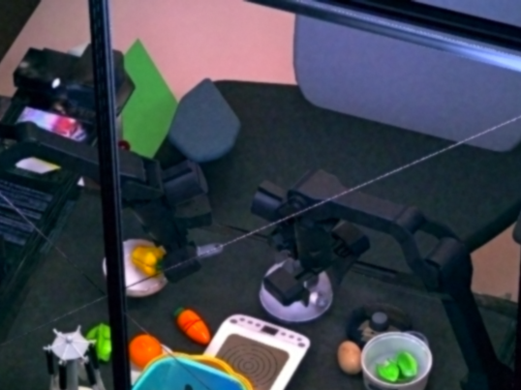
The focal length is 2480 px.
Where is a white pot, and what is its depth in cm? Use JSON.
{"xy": [383, 346], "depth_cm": 417.2}
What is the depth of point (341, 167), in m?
4.82
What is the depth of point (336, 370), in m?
4.17
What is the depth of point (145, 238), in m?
4.38
